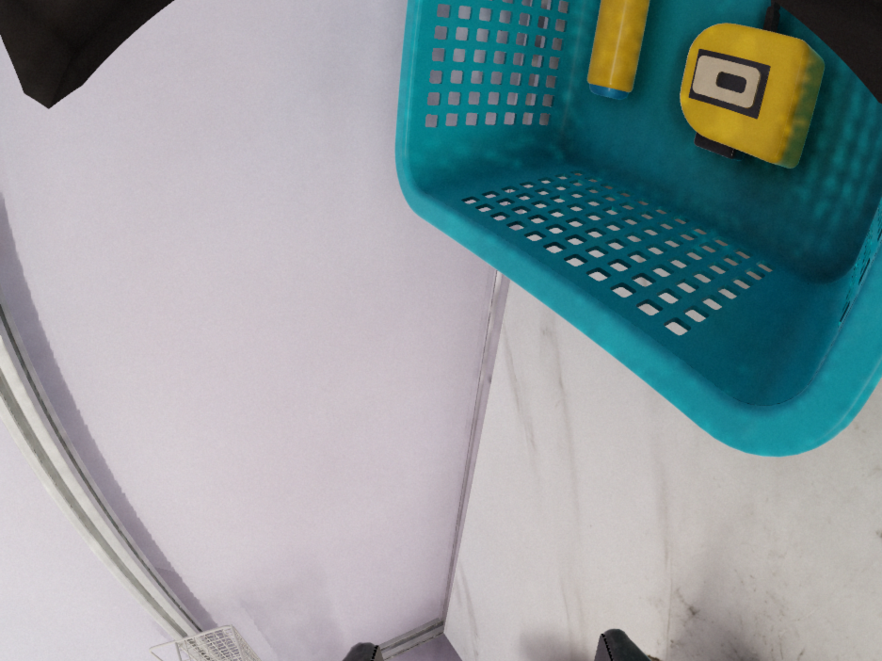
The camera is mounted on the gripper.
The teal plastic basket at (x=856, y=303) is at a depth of 8.6cm.
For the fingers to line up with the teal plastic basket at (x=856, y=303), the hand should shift 8.7cm to the right.
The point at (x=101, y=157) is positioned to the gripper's left.
